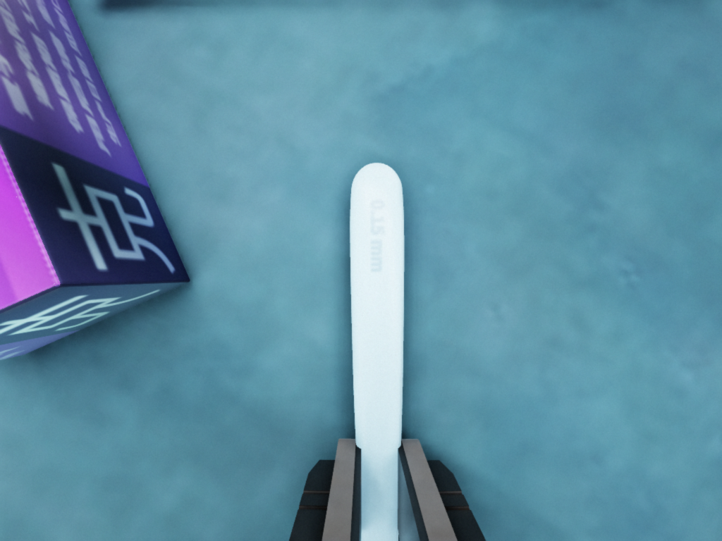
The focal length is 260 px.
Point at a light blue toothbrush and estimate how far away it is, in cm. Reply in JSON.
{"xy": [371, 437], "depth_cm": 7.0}
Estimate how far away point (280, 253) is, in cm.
8.7
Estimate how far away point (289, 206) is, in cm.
8.7
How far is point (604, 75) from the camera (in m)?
0.088
